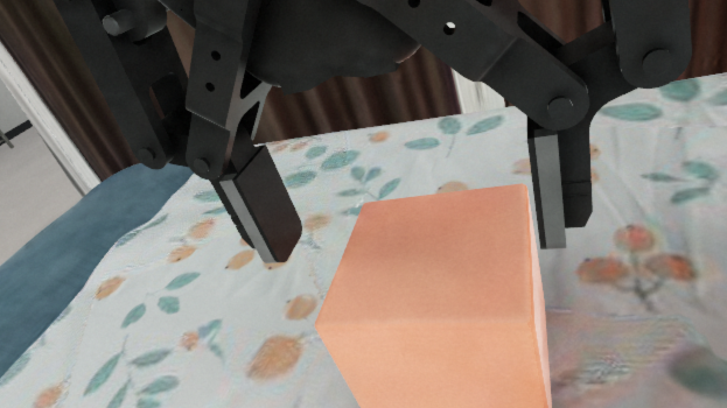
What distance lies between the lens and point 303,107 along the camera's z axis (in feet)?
1.705

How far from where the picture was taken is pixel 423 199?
0.197 meters

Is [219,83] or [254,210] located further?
[254,210]

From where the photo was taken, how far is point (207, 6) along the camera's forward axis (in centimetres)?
10.4

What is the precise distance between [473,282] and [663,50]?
0.273 ft

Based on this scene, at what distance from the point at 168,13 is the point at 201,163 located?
0.401 metres

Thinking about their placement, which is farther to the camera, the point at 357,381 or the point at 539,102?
the point at 357,381

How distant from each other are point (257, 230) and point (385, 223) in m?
0.058

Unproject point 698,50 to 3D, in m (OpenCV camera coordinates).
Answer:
(0.298, -0.136, 0.422)

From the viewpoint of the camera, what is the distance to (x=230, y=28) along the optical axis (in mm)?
106

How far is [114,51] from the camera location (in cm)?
12.6

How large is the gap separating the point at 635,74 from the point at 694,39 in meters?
0.416

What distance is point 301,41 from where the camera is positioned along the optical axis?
11.2 cm

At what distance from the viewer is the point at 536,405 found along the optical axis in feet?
0.503

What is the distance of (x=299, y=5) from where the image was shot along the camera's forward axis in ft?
0.351

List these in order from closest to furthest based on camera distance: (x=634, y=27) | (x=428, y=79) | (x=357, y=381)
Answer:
(x=634, y=27) → (x=357, y=381) → (x=428, y=79)

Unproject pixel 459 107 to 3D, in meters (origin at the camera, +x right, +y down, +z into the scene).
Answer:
(0.102, -0.102, 0.500)

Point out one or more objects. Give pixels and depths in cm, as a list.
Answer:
- orange cube block (462,356): 14.7 cm
